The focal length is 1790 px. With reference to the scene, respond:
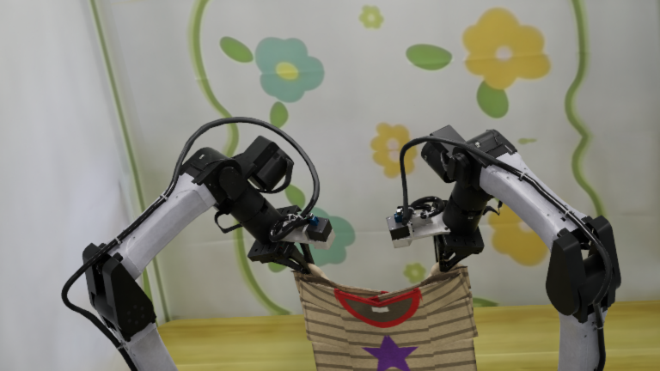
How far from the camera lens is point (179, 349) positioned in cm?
332.9

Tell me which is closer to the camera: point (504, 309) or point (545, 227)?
point (545, 227)

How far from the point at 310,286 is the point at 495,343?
0.424 metres

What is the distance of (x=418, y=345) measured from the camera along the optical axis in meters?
2.951

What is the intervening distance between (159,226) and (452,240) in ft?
1.483

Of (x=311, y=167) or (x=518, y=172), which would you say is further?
(x=311, y=167)

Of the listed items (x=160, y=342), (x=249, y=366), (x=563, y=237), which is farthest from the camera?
(x=249, y=366)

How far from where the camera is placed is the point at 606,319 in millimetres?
3182

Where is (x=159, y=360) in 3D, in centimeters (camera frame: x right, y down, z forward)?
(-26.8, 27.4, 280.5)

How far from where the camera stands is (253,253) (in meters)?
2.856

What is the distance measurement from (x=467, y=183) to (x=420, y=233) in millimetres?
136

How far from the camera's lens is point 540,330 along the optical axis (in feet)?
10.461

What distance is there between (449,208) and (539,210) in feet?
0.712

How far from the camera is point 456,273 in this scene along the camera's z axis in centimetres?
288.1

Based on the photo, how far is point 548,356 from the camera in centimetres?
311.4

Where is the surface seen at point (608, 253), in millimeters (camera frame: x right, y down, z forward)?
(399, 98, 2564)

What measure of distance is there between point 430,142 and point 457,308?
311 millimetres

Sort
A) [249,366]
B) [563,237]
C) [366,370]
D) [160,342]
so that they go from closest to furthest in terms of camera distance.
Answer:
[563,237] < [160,342] < [366,370] < [249,366]

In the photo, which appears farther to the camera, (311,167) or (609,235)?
(311,167)

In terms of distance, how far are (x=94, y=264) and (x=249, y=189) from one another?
26.8 cm

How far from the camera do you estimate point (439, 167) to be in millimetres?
2752

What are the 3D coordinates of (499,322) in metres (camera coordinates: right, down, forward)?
(0.307, 0.248, 3.231)

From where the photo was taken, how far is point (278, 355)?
10.684 ft
